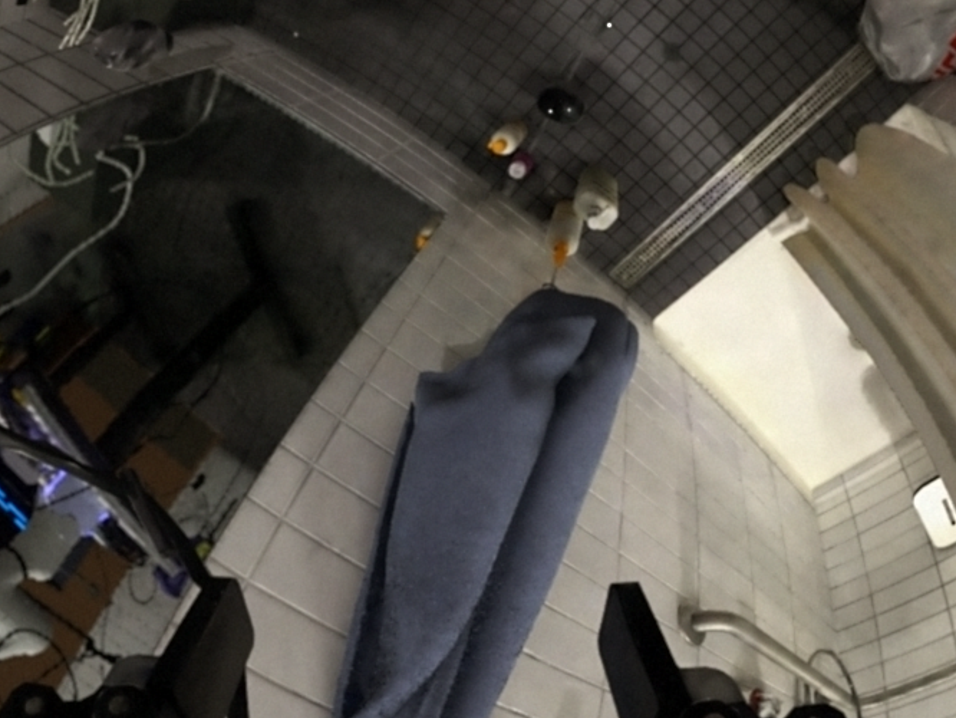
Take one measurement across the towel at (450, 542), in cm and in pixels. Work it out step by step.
Real span ≈ 18.3 cm
Edge pixels: (379, 516), (553, 581)
Span in pixels = √((553 − 379)² + (581 − 516)²) = 186 px
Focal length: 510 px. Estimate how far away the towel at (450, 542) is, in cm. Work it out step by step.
Distance from the camera = focal length × real span / span in pixels = 510 × 18.3 / 186 = 50.2 cm
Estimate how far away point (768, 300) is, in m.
1.163
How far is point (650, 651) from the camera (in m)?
0.085
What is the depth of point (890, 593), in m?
1.027
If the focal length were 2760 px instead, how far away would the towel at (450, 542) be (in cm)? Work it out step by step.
Distance from the camera = focal length × real span / span in pixels = 2760 × 18.3 / 186 = 271.5 cm
